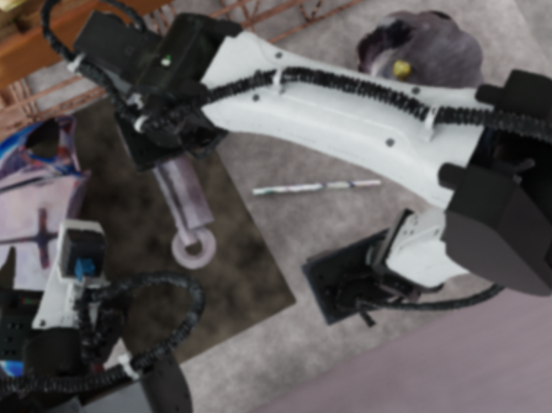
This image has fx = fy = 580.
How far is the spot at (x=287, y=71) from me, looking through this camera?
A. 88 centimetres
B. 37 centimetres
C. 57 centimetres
B
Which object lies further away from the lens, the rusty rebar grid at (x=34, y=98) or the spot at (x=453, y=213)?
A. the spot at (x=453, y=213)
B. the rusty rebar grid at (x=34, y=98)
B
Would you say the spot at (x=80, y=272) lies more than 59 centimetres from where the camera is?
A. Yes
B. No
B
